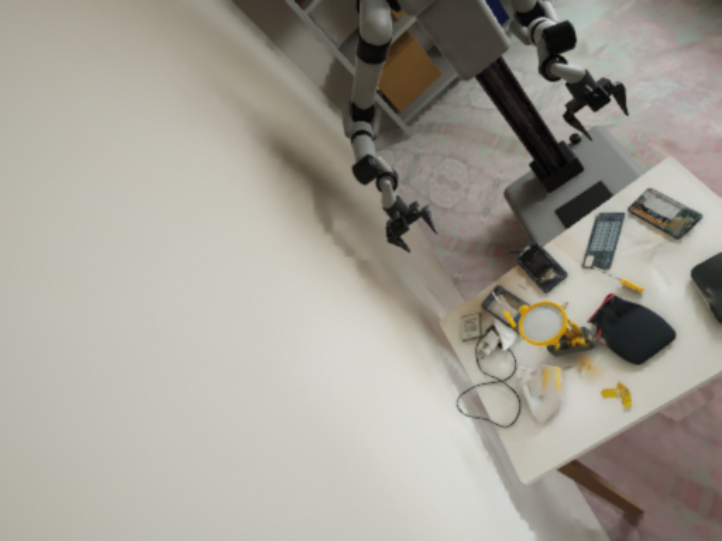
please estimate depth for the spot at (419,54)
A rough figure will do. 10 feet
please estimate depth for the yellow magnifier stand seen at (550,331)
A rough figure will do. 4 feet
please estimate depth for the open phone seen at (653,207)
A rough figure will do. 4 feet
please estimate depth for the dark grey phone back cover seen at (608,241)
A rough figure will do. 4 feet
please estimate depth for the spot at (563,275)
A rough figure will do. 5 feet
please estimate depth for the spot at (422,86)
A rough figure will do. 11 feet
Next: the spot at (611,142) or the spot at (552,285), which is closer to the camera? the spot at (552,285)
